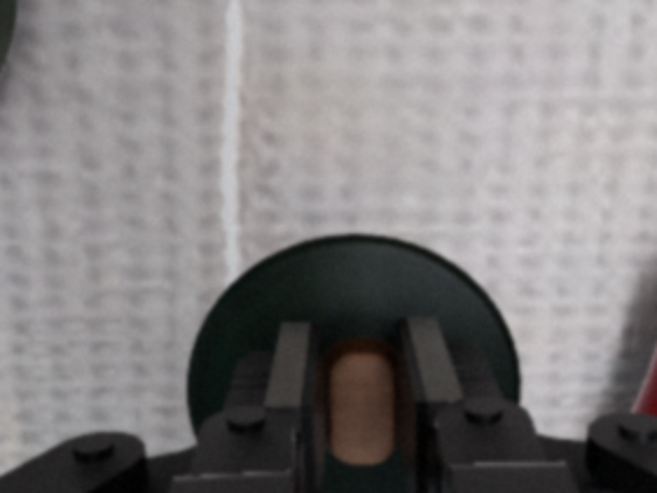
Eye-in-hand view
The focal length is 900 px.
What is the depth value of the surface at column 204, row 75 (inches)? The z-distance from the camera to the surface at column 204, row 75 is 10.7 inches.
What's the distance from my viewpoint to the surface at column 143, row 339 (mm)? The surface at column 143, row 339 appears at a camera distance of 293 millimetres.
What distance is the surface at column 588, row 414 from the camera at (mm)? The estimated depth of the surface at column 588, row 414 from the camera is 303 millimetres.
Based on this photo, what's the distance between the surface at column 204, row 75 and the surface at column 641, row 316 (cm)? Taking depth into account, the surface at column 204, row 75 and the surface at column 641, row 316 are 15.9 centimetres apart.
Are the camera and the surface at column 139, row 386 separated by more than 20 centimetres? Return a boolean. True
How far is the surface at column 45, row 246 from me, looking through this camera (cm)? From where the picture was taken, the surface at column 45, row 246 is about 28.4 centimetres away.
